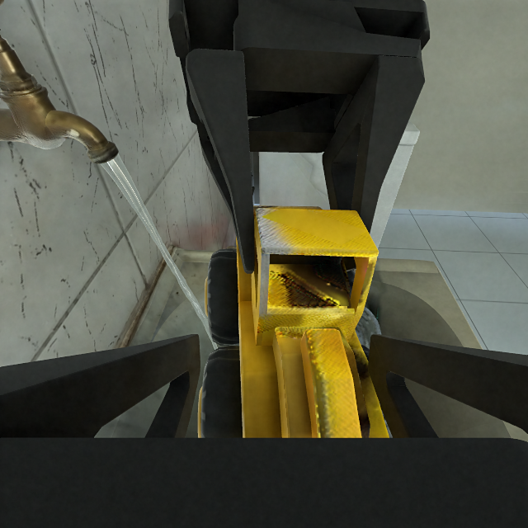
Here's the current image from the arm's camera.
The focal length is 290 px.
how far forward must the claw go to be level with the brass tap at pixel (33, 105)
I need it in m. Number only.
0.111

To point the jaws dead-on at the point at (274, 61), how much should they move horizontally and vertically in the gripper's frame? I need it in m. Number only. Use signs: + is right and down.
(-0.004, -0.103)

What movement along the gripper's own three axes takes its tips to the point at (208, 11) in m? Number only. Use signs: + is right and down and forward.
(-0.028, -0.122, 0.032)

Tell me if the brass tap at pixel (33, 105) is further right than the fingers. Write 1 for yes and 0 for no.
0

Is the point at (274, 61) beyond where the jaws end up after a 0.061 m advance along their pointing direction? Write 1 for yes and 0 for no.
0

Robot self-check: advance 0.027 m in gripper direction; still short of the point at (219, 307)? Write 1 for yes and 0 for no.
1

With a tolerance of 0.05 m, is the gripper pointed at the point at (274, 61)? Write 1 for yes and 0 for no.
0

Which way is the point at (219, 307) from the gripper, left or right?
left

